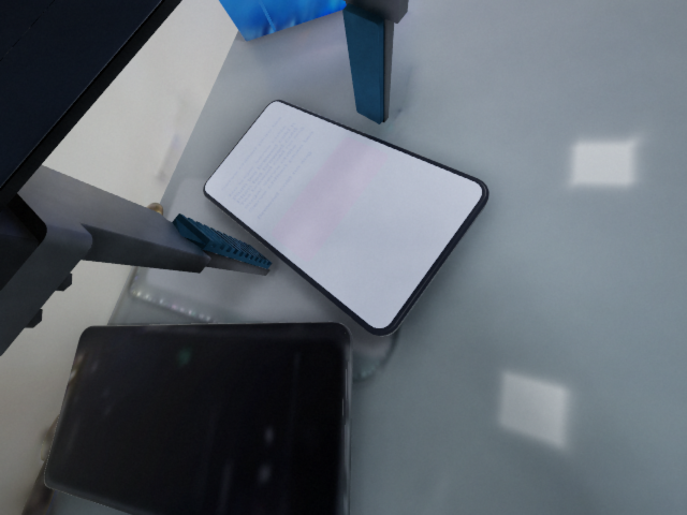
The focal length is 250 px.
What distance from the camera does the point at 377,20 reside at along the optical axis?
0.277 feet

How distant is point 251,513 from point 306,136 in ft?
0.580

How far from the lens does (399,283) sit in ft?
0.345

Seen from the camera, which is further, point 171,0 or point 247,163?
point 247,163

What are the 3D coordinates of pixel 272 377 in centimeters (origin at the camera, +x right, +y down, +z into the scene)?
(-3.1, 5.2, 11.0)

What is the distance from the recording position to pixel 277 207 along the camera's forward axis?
0.455ft

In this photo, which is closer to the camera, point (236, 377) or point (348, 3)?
point (348, 3)

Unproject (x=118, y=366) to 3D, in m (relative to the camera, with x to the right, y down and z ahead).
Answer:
(-0.124, 0.060, 0.139)

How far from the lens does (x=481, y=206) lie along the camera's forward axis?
105 millimetres

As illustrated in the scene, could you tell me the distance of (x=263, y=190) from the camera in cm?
14.6

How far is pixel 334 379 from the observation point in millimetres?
101

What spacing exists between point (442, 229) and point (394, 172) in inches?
1.48

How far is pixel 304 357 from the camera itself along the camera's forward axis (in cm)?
10.8

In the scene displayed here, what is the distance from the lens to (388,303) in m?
0.104

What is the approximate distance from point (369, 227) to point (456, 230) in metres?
0.037

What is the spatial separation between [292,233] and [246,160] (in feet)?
0.217

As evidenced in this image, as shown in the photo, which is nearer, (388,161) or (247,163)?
(388,161)

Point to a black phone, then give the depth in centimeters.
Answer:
[161, 449], 11.5 centimeters
